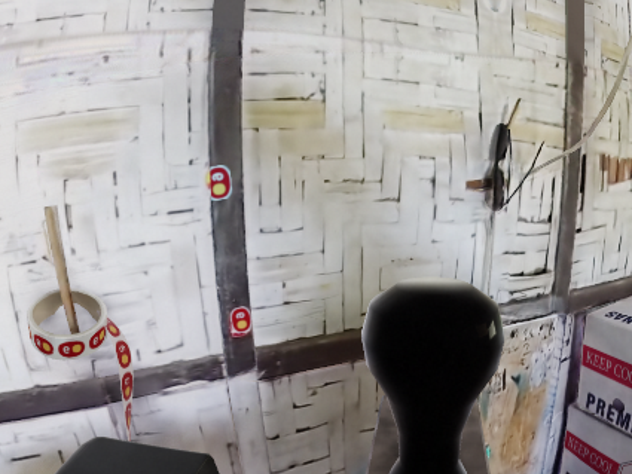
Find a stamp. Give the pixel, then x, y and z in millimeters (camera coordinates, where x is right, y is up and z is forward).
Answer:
[454,360], at (29, -26, 95)

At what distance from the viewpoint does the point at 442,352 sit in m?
0.096

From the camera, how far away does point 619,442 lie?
0.770 metres

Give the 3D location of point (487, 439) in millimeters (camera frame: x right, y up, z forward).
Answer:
(327, -395, 827)

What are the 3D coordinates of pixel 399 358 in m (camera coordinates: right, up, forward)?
(0.018, -0.026, 0.099)

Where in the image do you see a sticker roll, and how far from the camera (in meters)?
(36, 311), 0.513 meters

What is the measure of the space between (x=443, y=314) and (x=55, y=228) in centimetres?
51.4

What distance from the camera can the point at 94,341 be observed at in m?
0.507

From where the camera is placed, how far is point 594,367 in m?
0.838

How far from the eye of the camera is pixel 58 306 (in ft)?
1.811

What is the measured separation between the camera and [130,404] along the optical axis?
546mm

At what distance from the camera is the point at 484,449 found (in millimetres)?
136

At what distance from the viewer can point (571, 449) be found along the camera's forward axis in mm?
902
